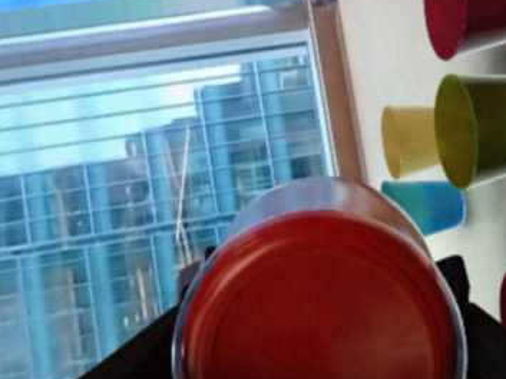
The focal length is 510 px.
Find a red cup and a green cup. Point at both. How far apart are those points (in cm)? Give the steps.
Red cup: pixel (373, 375), depth ≈ 9.0 cm
Green cup: pixel (473, 131), depth ≈ 37.1 cm
Gap across the image ≈ 13.7 cm
Depth gap = 37.1 - 9.0 = 28.1 cm
Straight-line distance = √(gap across the image² + depth gap²) = √(13.7² + 28.1²) = 31.3 cm
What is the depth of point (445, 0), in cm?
35.2
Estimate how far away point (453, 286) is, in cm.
19.1
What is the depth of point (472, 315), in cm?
10.2
